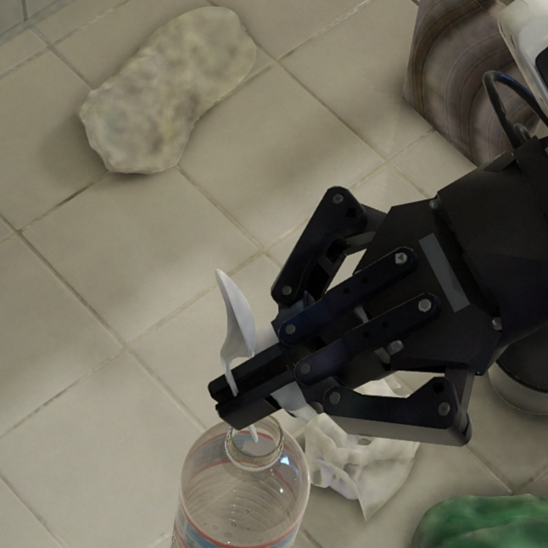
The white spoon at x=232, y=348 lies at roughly 662 millimeters from the camera.
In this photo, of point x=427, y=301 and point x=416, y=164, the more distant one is point x=416, y=164.
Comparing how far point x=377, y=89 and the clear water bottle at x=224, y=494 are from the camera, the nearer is the clear water bottle at x=224, y=494.
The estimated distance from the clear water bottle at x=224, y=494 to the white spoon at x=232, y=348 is 107 millimeters.
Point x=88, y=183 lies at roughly 1044 millimeters from the camera.
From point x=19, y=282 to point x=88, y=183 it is 87 millimeters.
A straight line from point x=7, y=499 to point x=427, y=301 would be 353 millimeters long.
